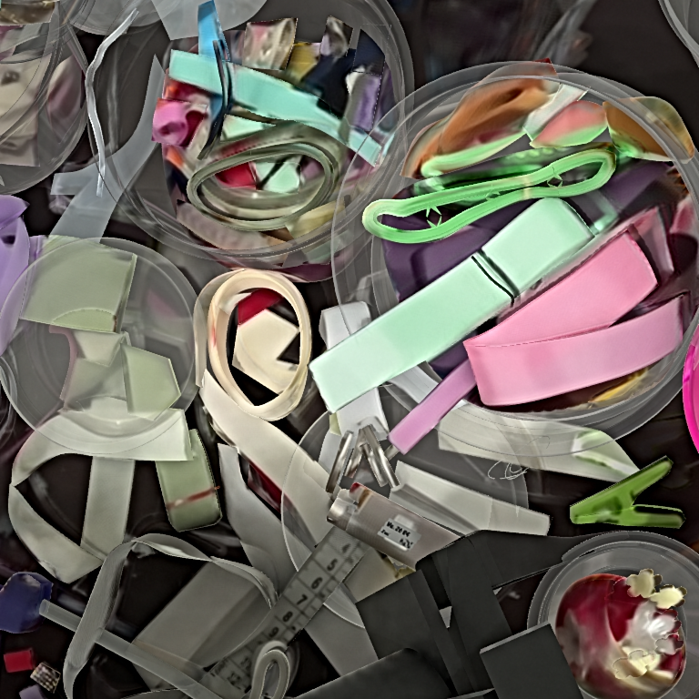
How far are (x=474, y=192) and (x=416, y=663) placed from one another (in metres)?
0.17

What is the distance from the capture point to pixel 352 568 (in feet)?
1.94

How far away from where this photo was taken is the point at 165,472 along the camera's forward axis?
612 mm

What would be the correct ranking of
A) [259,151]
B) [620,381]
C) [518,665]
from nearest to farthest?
1. [518,665]
2. [620,381]
3. [259,151]

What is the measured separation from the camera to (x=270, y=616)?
1.939 ft

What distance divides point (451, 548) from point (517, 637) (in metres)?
0.08

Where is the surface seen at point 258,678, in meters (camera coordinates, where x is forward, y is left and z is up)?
(0.581, 0.042, -0.154)

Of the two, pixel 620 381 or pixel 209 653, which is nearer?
pixel 620 381

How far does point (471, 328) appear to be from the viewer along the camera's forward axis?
48.7cm

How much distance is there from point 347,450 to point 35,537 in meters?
0.16

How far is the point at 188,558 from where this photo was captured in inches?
22.96

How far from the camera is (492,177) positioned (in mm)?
481

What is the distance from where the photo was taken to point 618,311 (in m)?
0.47

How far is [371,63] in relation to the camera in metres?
0.59

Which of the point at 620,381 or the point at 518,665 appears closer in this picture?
the point at 518,665

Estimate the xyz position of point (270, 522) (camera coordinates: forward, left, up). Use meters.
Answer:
(0.604, 0.038, -0.084)

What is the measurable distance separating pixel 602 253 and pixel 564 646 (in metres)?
0.16
